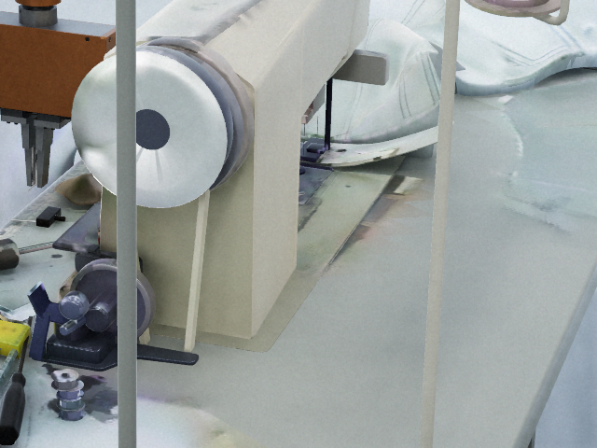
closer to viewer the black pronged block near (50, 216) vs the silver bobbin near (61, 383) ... the silver bobbin
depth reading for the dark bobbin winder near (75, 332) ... 1.73m
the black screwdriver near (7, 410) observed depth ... 1.62m
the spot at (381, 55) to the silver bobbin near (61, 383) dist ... 0.64m
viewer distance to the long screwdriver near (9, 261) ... 1.88m
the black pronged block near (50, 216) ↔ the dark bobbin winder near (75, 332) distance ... 0.28m
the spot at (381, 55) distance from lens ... 2.13m
